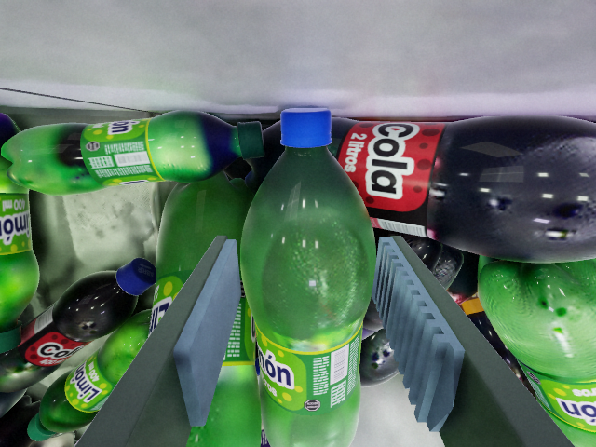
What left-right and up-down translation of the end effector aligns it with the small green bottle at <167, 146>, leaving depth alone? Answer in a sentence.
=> For a straight-on approach to the small green bottle at <167, 146>, shift the end effector 10.2cm left and 1.7cm up.
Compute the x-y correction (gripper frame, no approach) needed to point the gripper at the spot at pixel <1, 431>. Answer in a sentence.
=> Aligning the claw with the spot at pixel <1, 431> in gripper coordinates takes 30.7cm left and 26.2cm down.
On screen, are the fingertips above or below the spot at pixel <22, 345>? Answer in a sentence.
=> In the photo, the fingertips are above the spot at pixel <22, 345>.
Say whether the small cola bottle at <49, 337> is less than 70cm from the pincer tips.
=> yep
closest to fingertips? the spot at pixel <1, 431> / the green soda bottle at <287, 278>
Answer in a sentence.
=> Of the two candidates, the spot at pixel <1, 431> and the green soda bottle at <287, 278>, the one nearest the TCP is the green soda bottle at <287, 278>.
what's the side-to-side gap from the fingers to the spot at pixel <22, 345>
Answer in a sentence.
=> The horizontal offset in the image from the tool tip to the spot at pixel <22, 345> is 25.5cm left.
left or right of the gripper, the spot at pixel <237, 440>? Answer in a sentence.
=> Relative to the end effector, the spot at pixel <237, 440> falls on the left.
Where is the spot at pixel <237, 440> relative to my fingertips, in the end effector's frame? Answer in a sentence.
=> The hand-frame displacement from the fingertips to the spot at pixel <237, 440> is 4.4cm left, 15.9cm down and 3.5cm forward.
